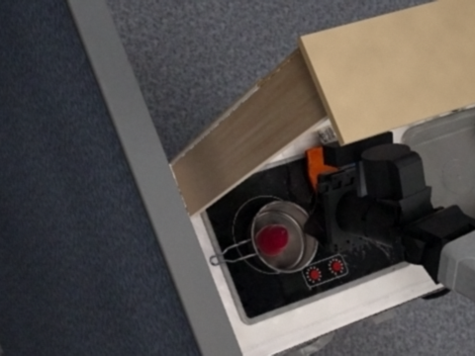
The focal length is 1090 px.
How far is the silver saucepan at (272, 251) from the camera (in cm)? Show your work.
Real size ≈ 8.3 cm
Endpoints: (248, 227), (292, 272)
Apparent size = √((292 - 248)² + (272 - 227)²) = 63 px
Depth = focal length · real size / apparent size = 1090 · 8.3 / 63 = 143.6 cm
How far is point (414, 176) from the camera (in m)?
1.240
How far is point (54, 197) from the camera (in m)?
1.415
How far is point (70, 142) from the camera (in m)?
1.300
